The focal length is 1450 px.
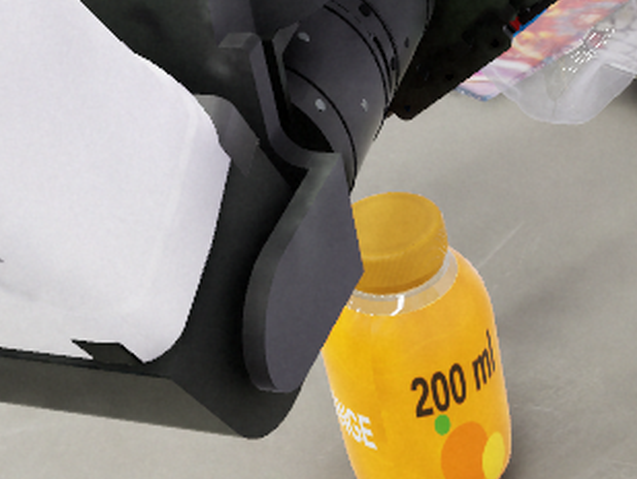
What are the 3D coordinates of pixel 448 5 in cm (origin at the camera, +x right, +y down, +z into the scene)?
(4.0, -7.1, 44.4)

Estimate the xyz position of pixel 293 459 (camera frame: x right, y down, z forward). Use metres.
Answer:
(-0.010, 0.087, 0.572)

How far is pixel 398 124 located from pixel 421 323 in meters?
0.29

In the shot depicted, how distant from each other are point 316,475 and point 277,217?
25.7cm

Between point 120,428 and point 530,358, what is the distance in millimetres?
174

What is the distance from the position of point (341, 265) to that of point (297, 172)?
0.082 ft

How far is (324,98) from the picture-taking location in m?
0.36

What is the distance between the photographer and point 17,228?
0.25 meters

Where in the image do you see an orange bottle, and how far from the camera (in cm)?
[398,440], 50.3 cm

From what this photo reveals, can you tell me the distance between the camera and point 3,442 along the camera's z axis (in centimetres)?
61.5

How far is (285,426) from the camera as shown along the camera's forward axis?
589mm

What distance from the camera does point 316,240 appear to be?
328 mm

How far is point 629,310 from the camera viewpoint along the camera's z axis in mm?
605

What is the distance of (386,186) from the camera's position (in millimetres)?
716

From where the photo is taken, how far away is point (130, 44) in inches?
13.07
